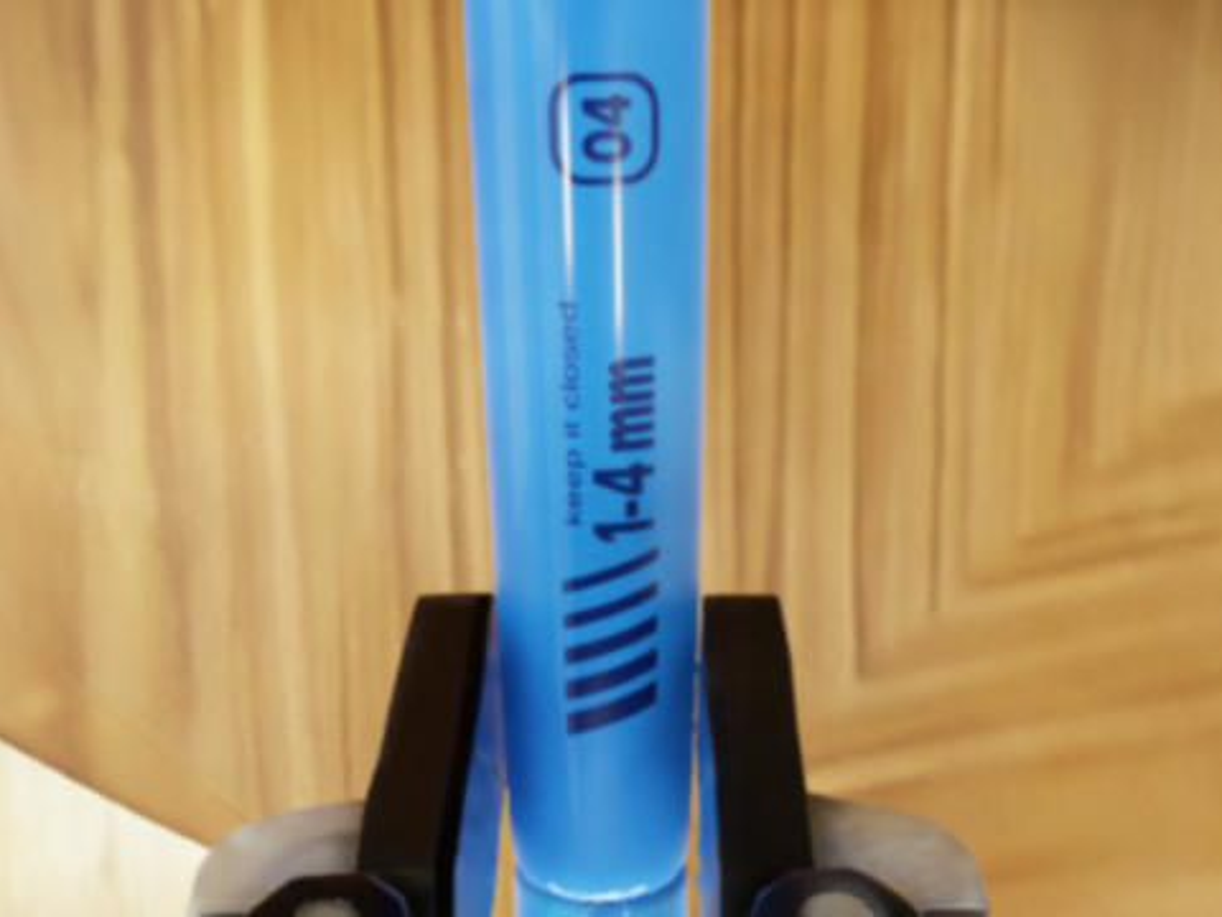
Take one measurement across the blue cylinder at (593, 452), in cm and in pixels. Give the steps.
Real span ≈ 1.7 cm
Edge pixels: (486, 452), (702, 452)
Span in pixels = 702 − 486 = 216 px
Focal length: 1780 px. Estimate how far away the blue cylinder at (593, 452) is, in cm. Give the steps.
Depth = focal length × real span ÷ span in pixels = 1780 × 1.7 ÷ 216 = 14.0 cm
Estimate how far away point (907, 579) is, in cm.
24.5
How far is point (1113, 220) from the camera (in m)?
0.229
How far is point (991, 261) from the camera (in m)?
0.231
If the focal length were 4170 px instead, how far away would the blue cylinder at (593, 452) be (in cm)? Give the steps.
Depth = focal length × real span ÷ span in pixels = 4170 × 1.7 ÷ 216 = 32.8 cm
